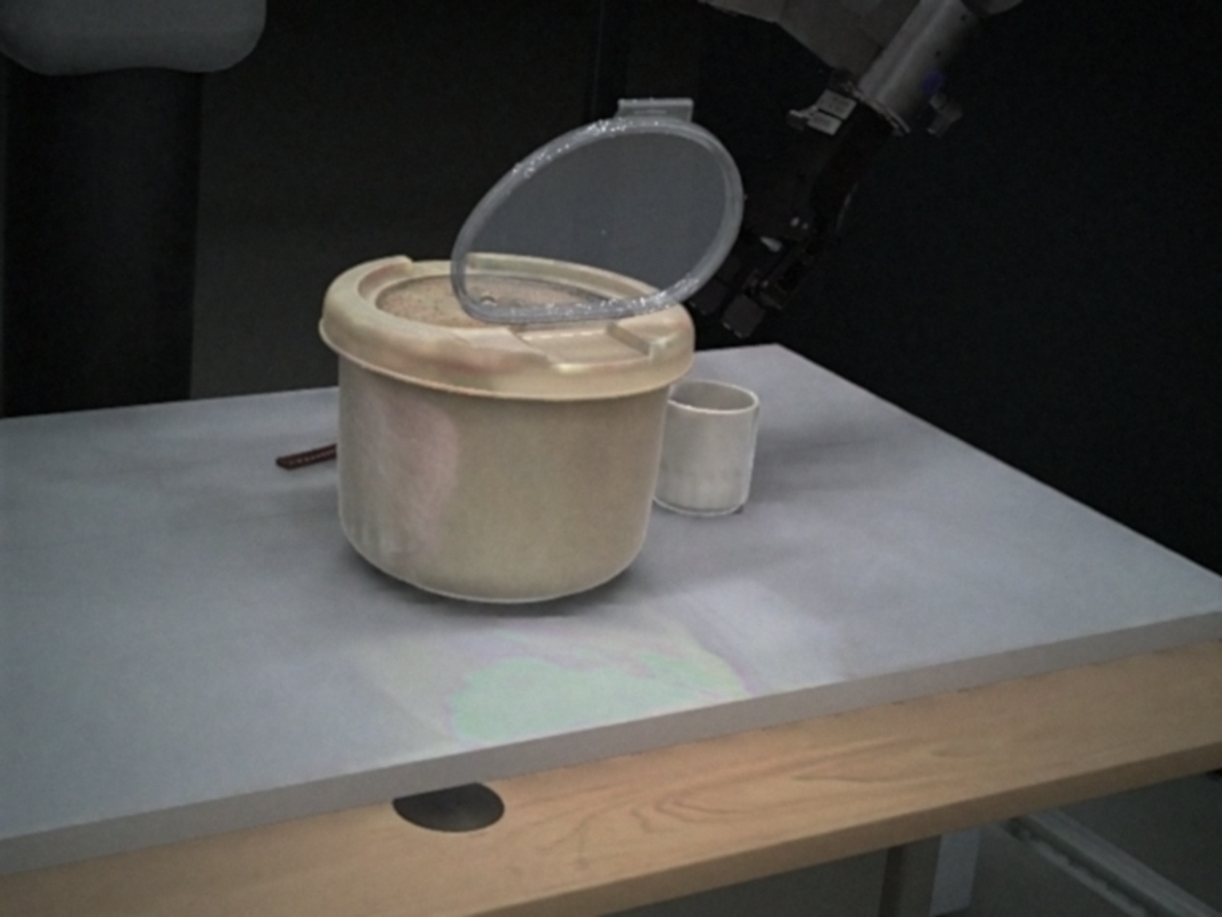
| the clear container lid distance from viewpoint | 1.3 m |
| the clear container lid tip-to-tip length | 0.2 m |
